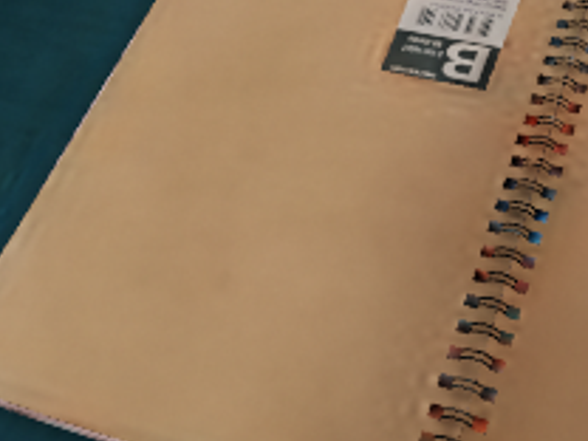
Operator: Straight-line distance, the brown spiral notebook at pixel (x=513, y=187) to the surface at (x=207, y=371)? Answer in a sentence.
Robot: The segment joining the brown spiral notebook at pixel (x=513, y=187) and the surface at (x=207, y=371) has a length of 10.6 centimetres.
Operator: Range to the brown spiral notebook at pixel (x=513, y=187)? Answer in a sentence.
Robot: The distance between the lens and the brown spiral notebook at pixel (x=513, y=187) is 31.8 centimetres.
Operator: Measured from the camera, is the surface at (x=224, y=57) farther than the surface at (x=281, y=354)?
Robot: yes
Operator: What distance separates the surface at (x=148, y=269) from the camera? Answer in a sentence.
Robot: Seen from the camera, the surface at (x=148, y=269) lies at a depth of 32.2 centimetres.
Operator: Guess how far the surface at (x=207, y=371) is from the lens. Answer in a sentence.
Robot: From where the picture was taken, the surface at (x=207, y=371) is about 30.3 centimetres away.
Operator: Estimate depth: the surface at (x=442, y=269). Answer in a sentence.
Robot: The scene depth at the surface at (x=442, y=269) is 30.8 centimetres.
